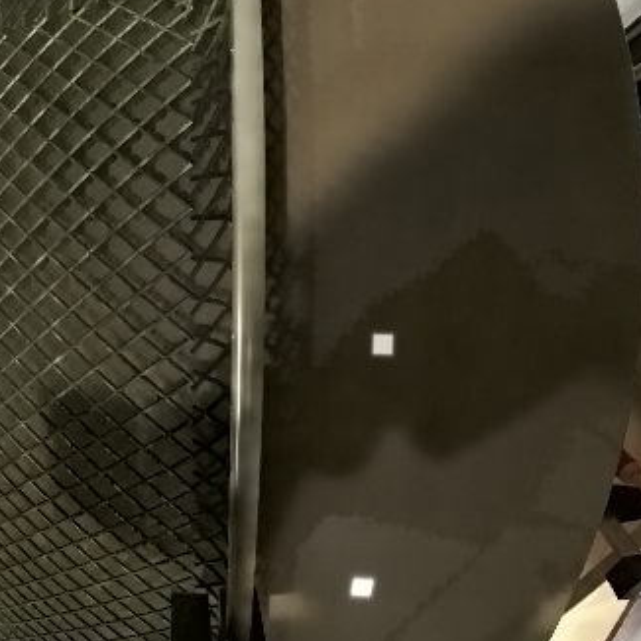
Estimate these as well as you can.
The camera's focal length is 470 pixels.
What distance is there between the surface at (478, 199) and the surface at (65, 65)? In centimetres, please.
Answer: 8.7 cm
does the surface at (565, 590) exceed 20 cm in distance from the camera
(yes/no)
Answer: no
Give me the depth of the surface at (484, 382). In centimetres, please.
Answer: 8.2 cm
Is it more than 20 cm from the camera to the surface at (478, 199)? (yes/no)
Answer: no
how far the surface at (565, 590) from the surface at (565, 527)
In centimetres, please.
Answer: 2.0 cm
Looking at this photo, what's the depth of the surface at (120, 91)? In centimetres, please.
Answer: 7.8 cm
